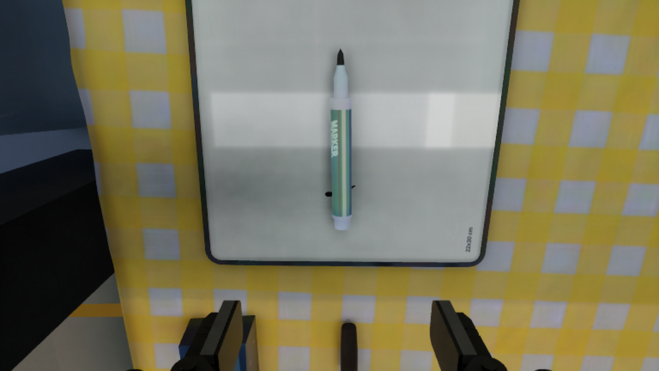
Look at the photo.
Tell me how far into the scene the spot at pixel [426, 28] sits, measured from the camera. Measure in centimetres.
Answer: 27.9 cm
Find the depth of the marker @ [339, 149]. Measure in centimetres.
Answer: 28.7 cm
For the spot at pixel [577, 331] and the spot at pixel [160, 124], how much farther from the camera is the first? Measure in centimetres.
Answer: 5.3 cm
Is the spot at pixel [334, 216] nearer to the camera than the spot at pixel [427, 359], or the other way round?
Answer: the spot at pixel [334, 216]
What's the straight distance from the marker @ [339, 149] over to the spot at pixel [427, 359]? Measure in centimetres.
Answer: 21.5 cm
